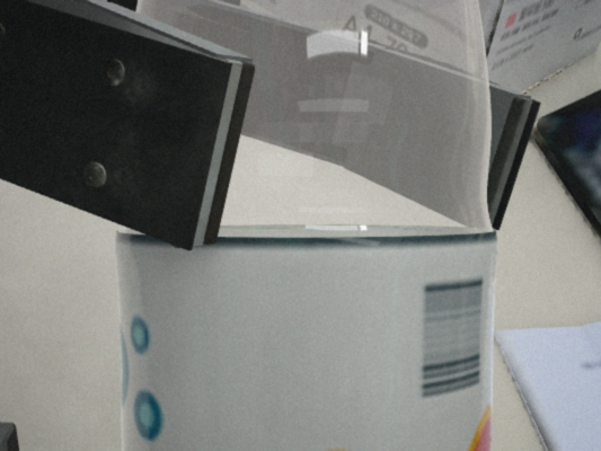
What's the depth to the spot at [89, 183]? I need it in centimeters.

12.0cm.

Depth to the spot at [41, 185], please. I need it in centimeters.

12.3cm.

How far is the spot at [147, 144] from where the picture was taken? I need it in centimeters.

11.5cm.

